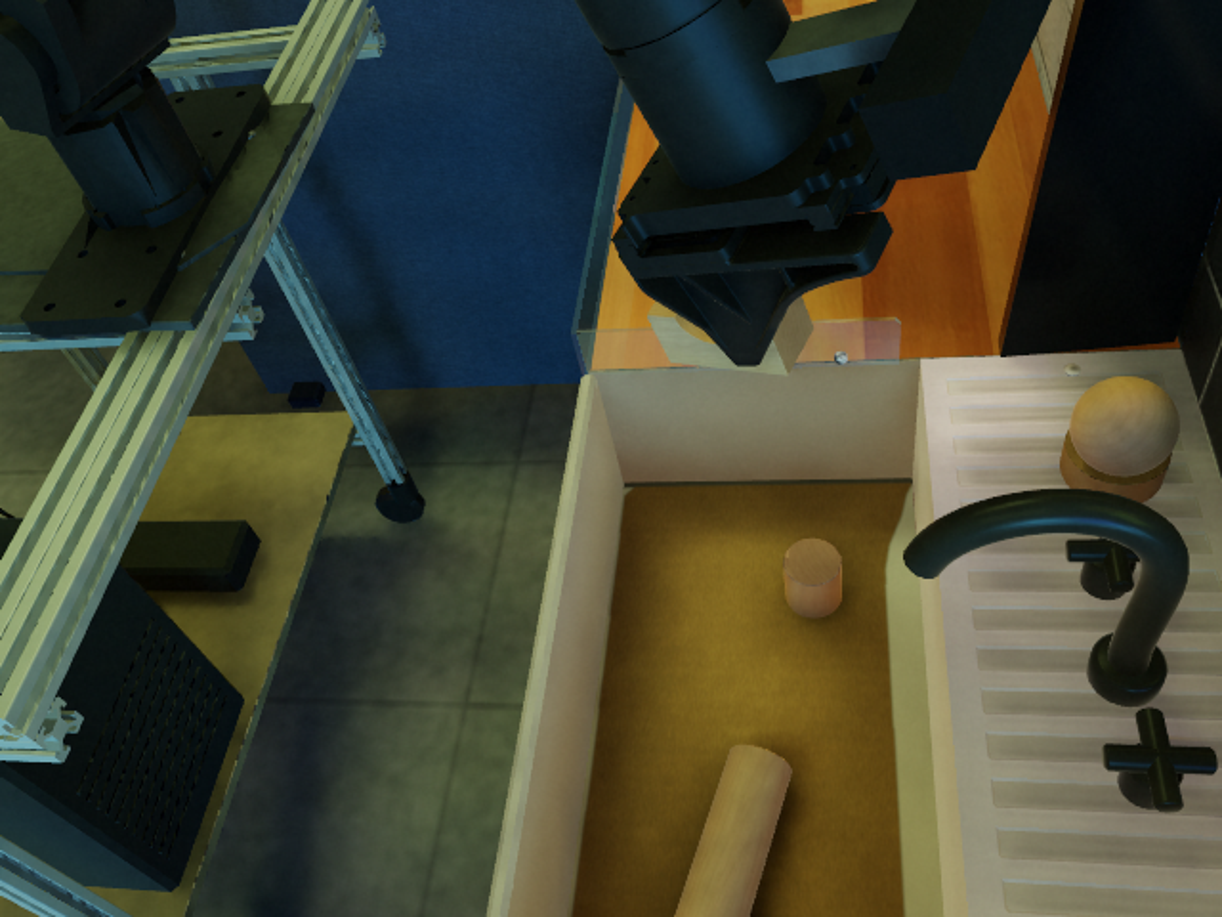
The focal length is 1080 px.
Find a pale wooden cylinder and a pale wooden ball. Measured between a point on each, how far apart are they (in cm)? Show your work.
Pale wooden cylinder: pixel (720, 847), depth ≈ 45.1 cm
Pale wooden ball: pixel (1112, 430), depth ≈ 42.4 cm
Offset across the image ≈ 23.1 cm
Depth offset = 45.1 − 42.4 = 2.7 cm
Straight-line distance = √(offset across the image² + depth offset²) = √(23.1² + 2.7²) = 23.3 cm
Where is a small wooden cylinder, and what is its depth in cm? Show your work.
Pixel: (810, 558)
Opposite edges: (812, 538), (812, 618)
Span in the image = 618 − 538 = 80 px
True span ≈ 4.1 cm
Distance from the camera = focal length × true span ÷ span in the image = 1080 × 4.1 ÷ 80 = 55.4 cm
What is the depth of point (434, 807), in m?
0.994
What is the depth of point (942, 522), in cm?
34.3
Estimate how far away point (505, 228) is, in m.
1.133
